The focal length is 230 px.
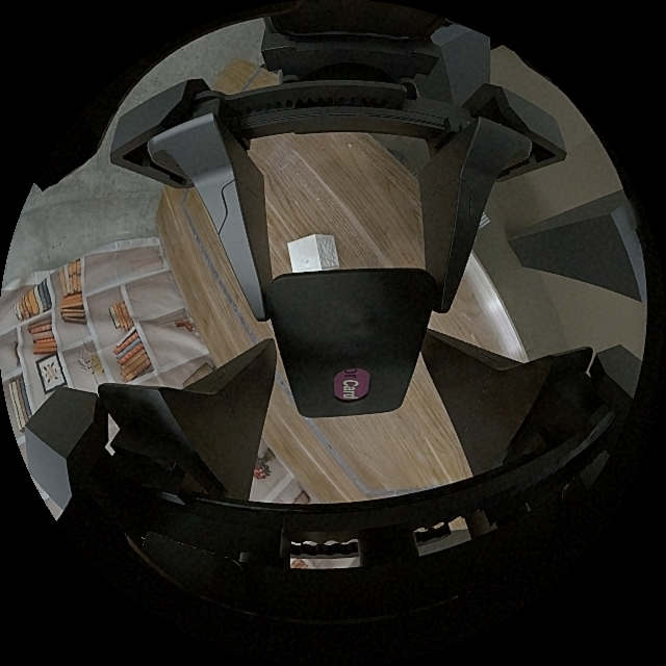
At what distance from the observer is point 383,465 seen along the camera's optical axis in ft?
1.469

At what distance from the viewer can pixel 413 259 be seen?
0.968 feet

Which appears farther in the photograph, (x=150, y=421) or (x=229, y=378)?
(x=229, y=378)

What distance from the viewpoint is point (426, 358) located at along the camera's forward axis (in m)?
0.103

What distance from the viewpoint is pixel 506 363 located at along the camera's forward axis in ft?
0.200

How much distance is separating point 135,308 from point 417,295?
860 mm

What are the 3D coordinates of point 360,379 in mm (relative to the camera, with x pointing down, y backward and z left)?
(24, -118, -14)

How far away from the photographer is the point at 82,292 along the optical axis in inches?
17.51

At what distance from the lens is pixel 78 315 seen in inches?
16.31

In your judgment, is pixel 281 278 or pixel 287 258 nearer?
pixel 281 278

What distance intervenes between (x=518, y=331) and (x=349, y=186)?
3.613ft

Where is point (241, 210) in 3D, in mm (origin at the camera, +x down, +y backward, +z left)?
(-39, -63, 29)

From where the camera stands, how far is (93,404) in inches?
1.09

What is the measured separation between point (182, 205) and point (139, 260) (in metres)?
0.297

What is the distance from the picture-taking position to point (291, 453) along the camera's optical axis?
0.624 meters

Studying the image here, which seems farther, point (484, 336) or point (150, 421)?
point (484, 336)

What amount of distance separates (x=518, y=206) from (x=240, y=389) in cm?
125.6
